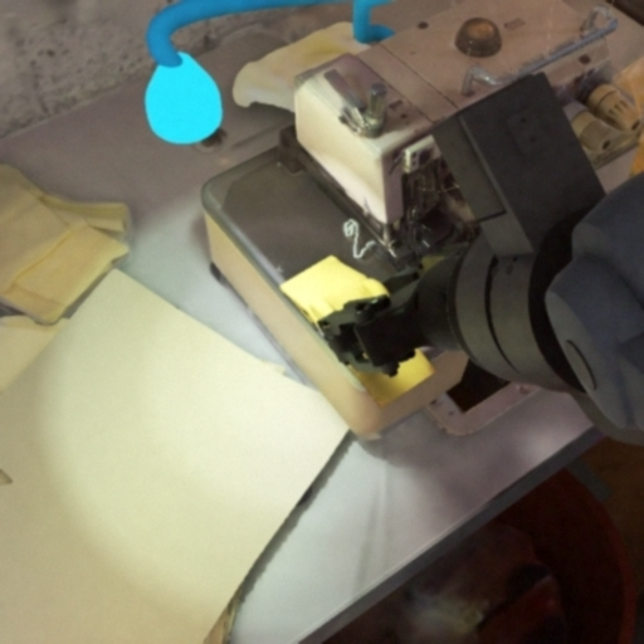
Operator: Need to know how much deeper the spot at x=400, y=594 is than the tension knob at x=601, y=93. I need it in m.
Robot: 0.370 metres
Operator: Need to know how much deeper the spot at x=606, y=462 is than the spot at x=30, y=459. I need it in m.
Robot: 0.769 metres
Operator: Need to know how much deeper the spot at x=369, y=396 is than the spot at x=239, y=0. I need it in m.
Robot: 0.125 metres
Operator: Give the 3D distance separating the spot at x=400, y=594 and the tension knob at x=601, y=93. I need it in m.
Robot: 0.588 metres
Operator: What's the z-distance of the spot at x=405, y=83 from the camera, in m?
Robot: 0.574 metres
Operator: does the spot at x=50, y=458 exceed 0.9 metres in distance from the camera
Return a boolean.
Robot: false
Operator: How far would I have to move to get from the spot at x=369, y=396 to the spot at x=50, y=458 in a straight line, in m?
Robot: 0.234 metres
